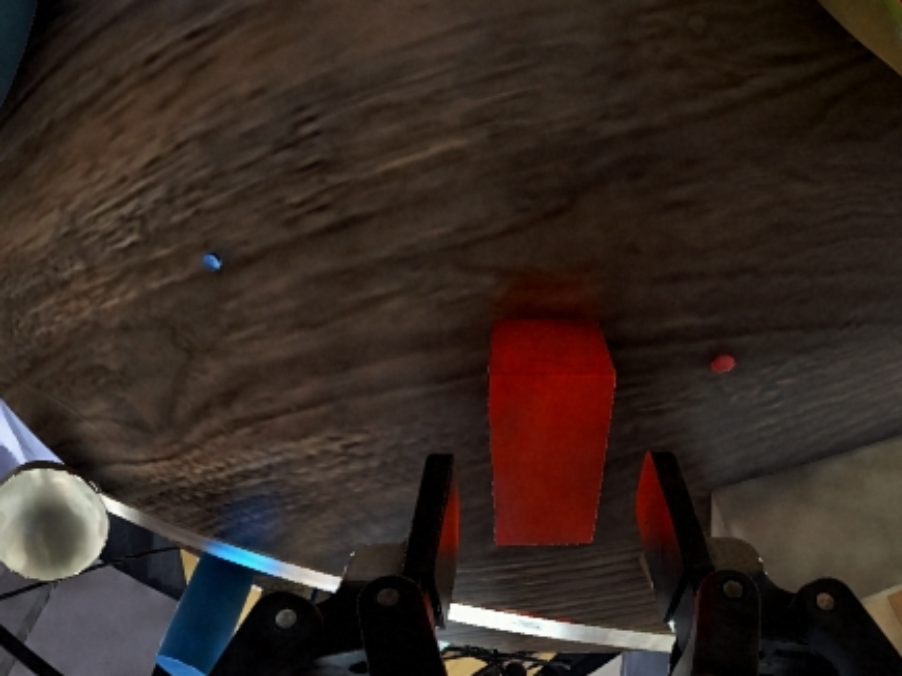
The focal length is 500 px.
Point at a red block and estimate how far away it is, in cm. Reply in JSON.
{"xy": [565, 390], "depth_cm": 11.4}
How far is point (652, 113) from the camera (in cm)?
10.5
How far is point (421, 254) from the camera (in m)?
0.126
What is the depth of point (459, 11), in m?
0.092
